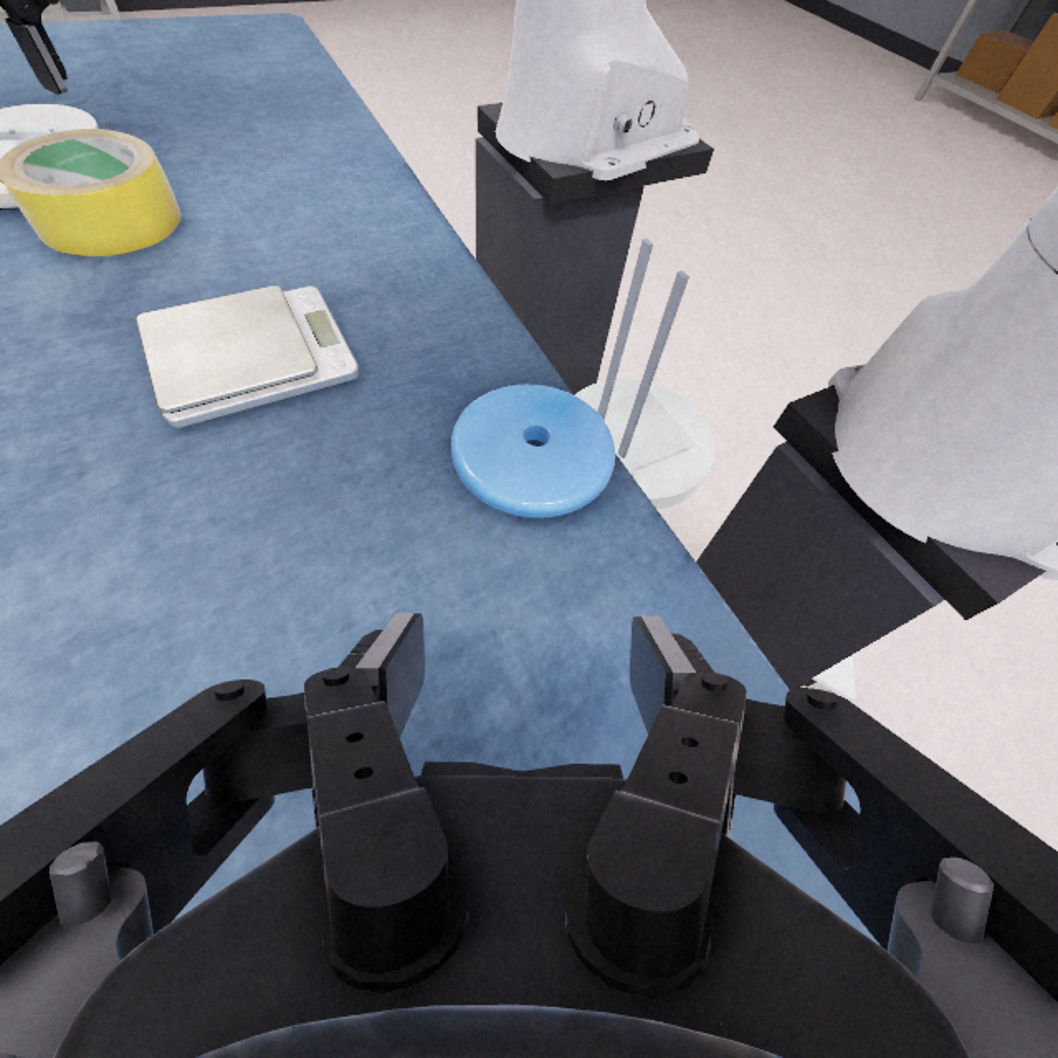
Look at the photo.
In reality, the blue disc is 10.5 centimetres wide.
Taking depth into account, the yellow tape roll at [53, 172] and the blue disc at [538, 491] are 49.3 centimetres apart.
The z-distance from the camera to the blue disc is 32.8 centimetres.
